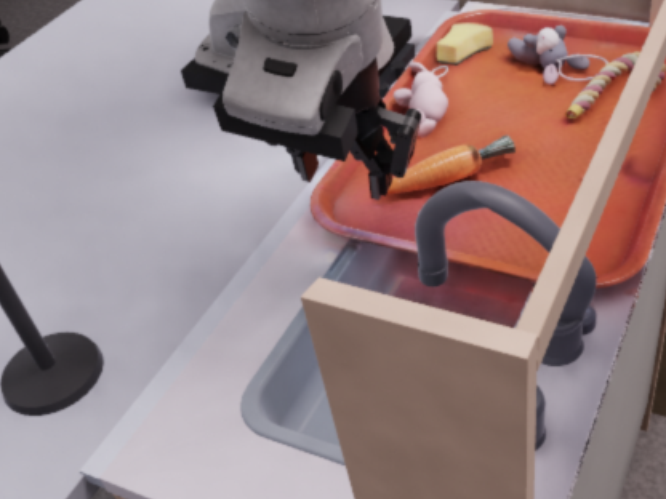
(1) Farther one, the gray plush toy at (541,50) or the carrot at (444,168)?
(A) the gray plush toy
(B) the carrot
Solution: A
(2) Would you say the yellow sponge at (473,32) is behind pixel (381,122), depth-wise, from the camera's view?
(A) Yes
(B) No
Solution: A
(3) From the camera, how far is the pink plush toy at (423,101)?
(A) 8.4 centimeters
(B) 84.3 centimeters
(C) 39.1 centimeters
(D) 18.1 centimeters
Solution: B
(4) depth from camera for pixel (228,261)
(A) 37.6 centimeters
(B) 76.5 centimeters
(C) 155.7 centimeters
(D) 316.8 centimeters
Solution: B
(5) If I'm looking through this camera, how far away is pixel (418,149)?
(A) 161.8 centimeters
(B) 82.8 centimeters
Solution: B
